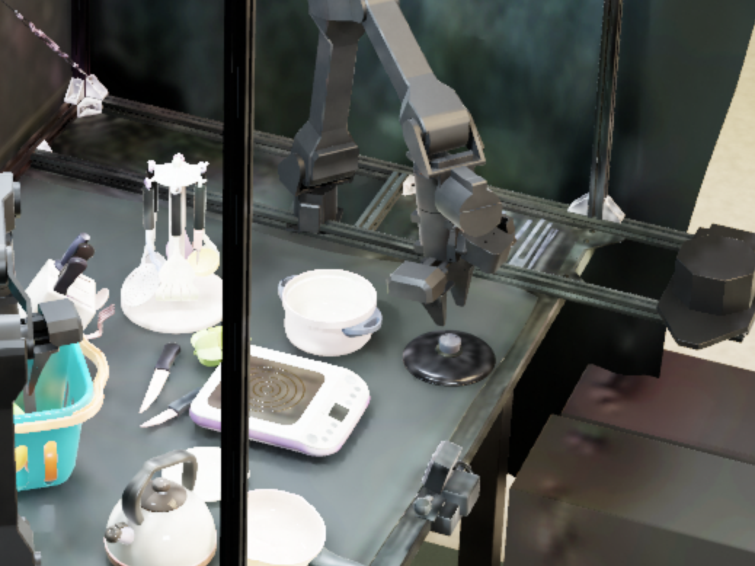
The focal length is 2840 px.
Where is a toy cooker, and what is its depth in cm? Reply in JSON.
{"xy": [333, 399], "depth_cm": 333.2}
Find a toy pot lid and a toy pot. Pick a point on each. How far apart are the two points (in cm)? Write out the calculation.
Toy pot lid: pixel (470, 363), depth ~ 343.4 cm
Toy pot: pixel (319, 323), depth ~ 342.1 cm
Offset in the image plane ~ 18.9 cm
Depth offset = 343.4 - 342.1 = 1.3 cm
Distance = sqrt(offset in the image plane**2 + depth offset**2) = sqrt(18.9**2 + 1.3**2) = 18.9 cm
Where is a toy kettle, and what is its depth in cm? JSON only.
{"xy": [170, 537], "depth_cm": 307.4}
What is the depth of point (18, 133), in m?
3.809
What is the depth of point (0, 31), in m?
3.686
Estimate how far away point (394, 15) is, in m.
3.375
